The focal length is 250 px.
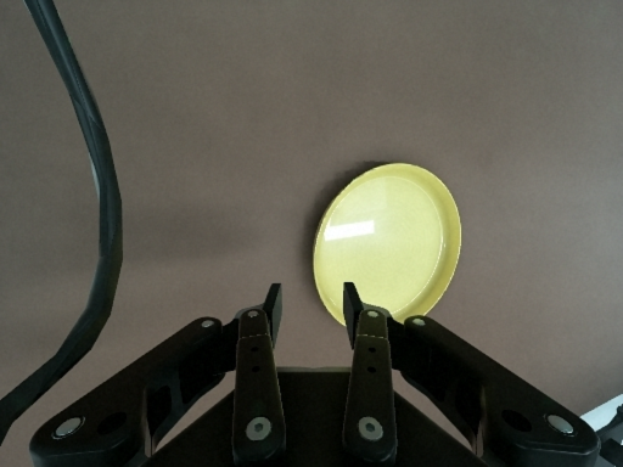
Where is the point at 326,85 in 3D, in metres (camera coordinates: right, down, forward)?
(0.014, -0.135, 0.224)

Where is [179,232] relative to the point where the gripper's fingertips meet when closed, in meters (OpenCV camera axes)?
(-0.110, -0.040, 0.046)

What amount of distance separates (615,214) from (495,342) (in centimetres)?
32.5

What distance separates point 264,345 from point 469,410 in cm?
7.5

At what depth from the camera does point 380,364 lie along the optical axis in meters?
0.075

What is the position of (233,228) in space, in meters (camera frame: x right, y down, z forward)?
(-0.070, -0.005, 0.218)

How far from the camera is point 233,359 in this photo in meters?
0.105

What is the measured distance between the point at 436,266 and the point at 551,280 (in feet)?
0.857

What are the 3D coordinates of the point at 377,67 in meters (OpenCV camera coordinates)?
(0.064, -0.160, 0.237)

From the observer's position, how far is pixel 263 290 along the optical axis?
23.8 cm

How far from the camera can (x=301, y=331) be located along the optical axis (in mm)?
260

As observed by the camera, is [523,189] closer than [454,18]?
No

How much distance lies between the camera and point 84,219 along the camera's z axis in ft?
0.596

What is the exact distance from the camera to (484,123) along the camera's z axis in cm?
29.5

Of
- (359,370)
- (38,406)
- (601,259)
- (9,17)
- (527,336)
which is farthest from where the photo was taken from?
(601,259)

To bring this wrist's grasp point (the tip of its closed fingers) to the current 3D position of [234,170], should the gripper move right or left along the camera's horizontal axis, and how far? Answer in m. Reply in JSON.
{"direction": "left", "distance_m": 0.067}

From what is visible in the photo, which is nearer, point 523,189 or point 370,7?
point 370,7

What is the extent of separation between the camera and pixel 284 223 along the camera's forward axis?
233mm

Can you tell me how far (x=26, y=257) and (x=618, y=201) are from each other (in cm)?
78.5

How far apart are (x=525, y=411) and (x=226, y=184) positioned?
0.213 m

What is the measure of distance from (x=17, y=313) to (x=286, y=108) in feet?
0.841

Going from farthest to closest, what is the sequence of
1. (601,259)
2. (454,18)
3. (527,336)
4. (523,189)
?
(601,259)
(527,336)
(523,189)
(454,18)

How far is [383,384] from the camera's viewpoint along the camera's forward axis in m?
0.067

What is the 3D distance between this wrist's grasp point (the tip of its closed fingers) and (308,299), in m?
0.103

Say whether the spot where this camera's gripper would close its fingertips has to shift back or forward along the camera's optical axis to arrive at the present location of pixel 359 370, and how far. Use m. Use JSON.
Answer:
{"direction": "back", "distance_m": 0.085}

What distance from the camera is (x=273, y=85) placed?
0.685 ft
